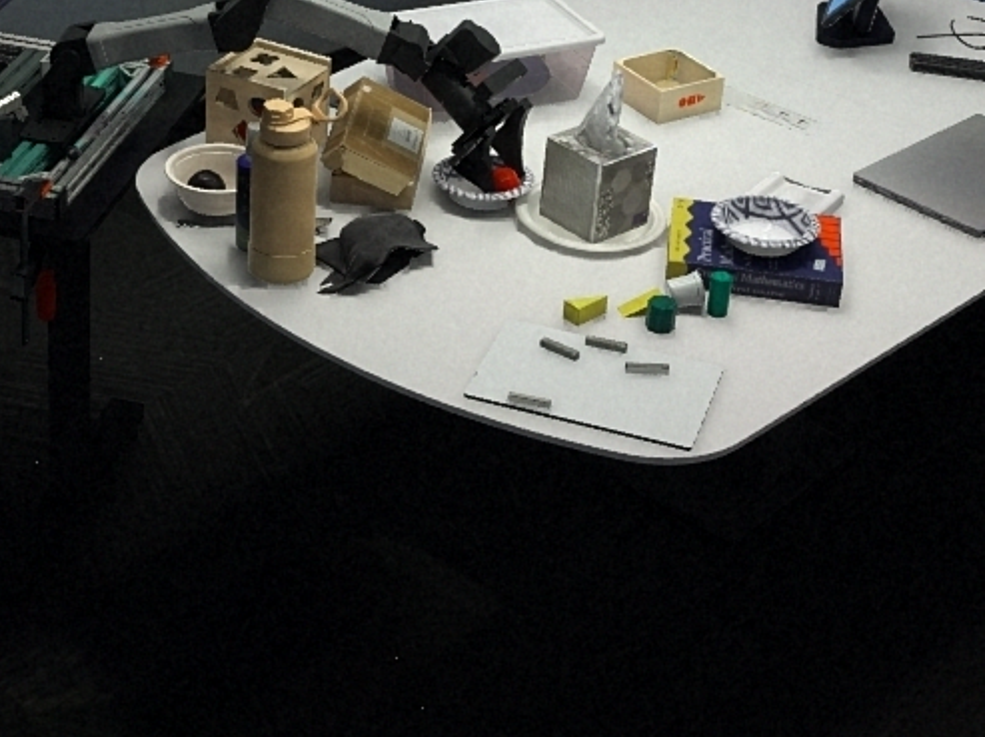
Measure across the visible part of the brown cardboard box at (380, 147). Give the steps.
Physical size ≈ 14.5 cm
Edge pixels: (329, 135), (423, 158)
Size in pixels = √((423 − 329)² + (158 − 135)²) = 97 px
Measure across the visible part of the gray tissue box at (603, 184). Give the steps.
Physical size ≈ 15.6 cm
Edge pixels: (543, 178), (650, 189)
Size in pixels = √((650 − 543)² + (189 − 178)²) = 108 px
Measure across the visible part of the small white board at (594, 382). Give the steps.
Physical size ≈ 29.2 cm
Edge pixels: (485, 356), (706, 409)
Size in pixels = √((706 − 485)² + (409 − 356)²) = 227 px
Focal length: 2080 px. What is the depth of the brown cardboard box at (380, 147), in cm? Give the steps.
Depth = focal length × physical size ÷ size in pixels = 2080 × 14.5 ÷ 97 = 310.9 cm
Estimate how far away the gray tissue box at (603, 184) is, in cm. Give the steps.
Depth = focal length × physical size ÷ size in pixels = 2080 × 15.6 ÷ 108 = 300.4 cm
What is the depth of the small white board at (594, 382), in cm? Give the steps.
Depth = focal length × physical size ÷ size in pixels = 2080 × 29.2 ÷ 227 = 267.6 cm
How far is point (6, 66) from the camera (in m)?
3.44
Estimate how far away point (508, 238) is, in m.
3.01
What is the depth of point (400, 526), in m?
3.60
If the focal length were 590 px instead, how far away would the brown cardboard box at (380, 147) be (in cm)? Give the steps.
Depth = focal length × physical size ÷ size in pixels = 590 × 14.5 ÷ 97 = 88.2 cm
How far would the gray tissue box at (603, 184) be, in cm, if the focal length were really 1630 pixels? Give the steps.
Depth = focal length × physical size ÷ size in pixels = 1630 × 15.6 ÷ 108 = 235.4 cm
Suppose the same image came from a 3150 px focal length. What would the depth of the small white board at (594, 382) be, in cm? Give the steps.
Depth = focal length × physical size ÷ size in pixels = 3150 × 29.2 ÷ 227 = 405.2 cm
